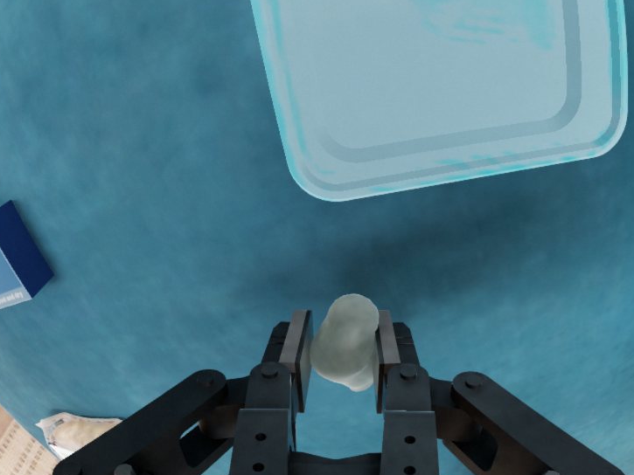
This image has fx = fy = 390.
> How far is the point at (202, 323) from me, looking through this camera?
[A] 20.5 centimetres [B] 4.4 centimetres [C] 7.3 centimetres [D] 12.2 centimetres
[A]
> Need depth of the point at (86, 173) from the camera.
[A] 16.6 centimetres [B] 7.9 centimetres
[A]
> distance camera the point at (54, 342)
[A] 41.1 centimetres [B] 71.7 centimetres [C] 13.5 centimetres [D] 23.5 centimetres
[D]
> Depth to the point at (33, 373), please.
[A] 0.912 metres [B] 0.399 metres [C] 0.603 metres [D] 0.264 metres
[D]
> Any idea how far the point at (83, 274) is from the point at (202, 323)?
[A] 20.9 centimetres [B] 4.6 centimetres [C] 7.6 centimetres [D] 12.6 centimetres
[C]
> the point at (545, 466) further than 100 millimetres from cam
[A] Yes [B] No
[B]
